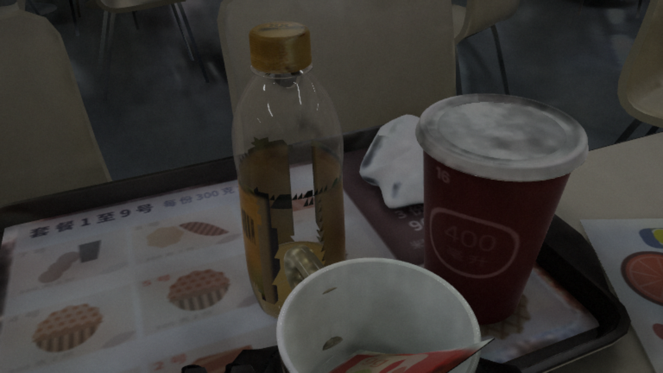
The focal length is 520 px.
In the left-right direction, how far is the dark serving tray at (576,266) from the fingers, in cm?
Right by 13 cm.
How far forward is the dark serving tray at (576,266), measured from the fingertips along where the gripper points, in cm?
13 cm.
